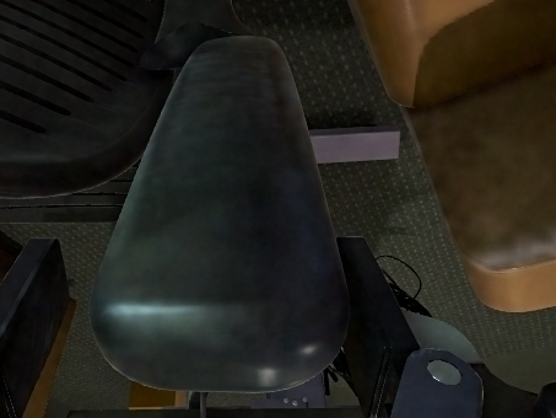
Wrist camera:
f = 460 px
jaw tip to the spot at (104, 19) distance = 256 mm.
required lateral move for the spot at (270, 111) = Right.
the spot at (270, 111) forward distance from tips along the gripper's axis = 42 mm.
